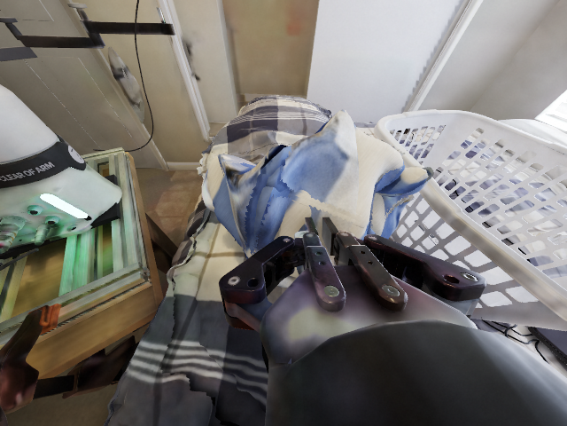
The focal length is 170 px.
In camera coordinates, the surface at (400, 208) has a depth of 0.29 meters.
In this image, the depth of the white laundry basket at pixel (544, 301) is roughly 0.22 meters.
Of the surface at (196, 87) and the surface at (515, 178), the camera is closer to the surface at (515, 178).
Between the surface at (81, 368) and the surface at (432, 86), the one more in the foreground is the surface at (81, 368).
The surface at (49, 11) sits 0.92 meters from the camera.
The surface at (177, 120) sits 1.38 meters from the camera.
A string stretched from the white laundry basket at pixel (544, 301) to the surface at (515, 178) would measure 0.85 meters.
